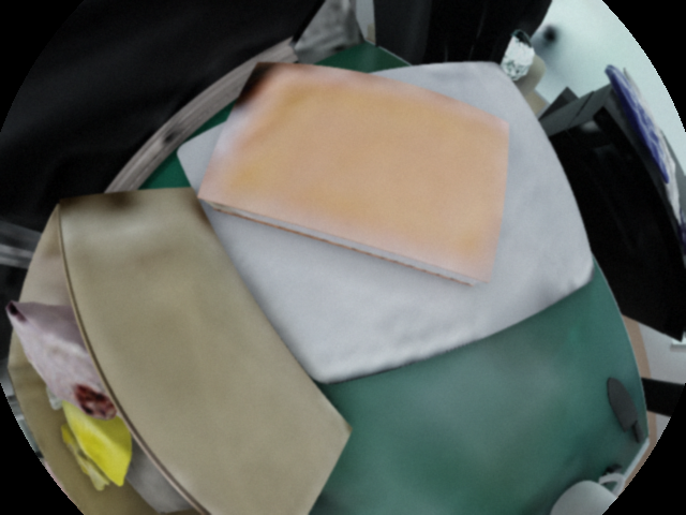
| the orange book seen at column 300, row 162 depth estimate | 179 millimeters |
| direct distance the orange book seen at column 300, row 162–pixel column 267, row 363 | 146 millimeters |
| closer: pixel column 170, row 318 or the light gray slab seen at column 377, row 324 | pixel column 170, row 318 |
| depth at pixel column 553, row 225 | 192 millimeters |
| pixel column 520, row 304 depth from viewpoint | 182 millimeters |
